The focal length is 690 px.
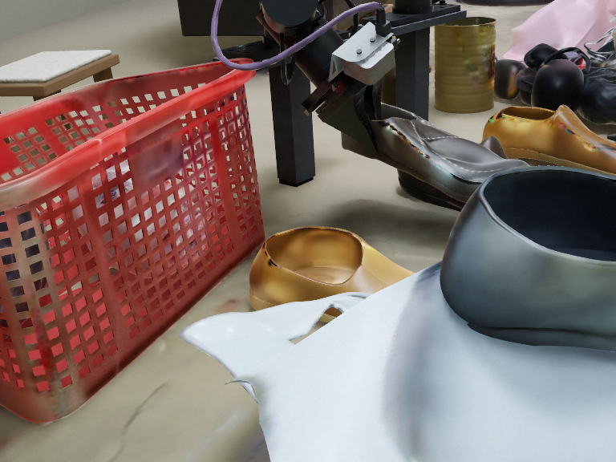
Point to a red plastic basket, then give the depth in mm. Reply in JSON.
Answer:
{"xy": [58, 333], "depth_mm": 742}

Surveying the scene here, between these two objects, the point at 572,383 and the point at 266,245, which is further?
the point at 266,245

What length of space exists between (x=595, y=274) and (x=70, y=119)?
2.513 feet

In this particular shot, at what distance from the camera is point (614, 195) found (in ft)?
1.287

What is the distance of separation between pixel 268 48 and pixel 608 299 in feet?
2.277

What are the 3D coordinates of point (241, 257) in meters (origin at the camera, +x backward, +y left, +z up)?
(-0.825, 0.081, -0.031)

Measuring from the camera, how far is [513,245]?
1.084 ft

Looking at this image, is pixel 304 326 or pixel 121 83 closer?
pixel 304 326

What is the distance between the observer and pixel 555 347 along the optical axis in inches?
14.45

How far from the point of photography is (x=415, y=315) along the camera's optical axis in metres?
0.362

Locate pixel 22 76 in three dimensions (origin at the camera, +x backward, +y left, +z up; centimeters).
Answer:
(-126.7, 52.7, 28.5)

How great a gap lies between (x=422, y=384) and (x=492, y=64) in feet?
3.635

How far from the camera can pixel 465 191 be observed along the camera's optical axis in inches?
29.07

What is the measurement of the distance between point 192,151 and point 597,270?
19.00 inches

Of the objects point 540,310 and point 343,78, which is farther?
point 343,78

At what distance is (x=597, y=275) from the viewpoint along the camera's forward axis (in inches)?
12.90

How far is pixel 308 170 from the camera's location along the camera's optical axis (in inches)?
41.46

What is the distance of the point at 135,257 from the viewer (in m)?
0.662
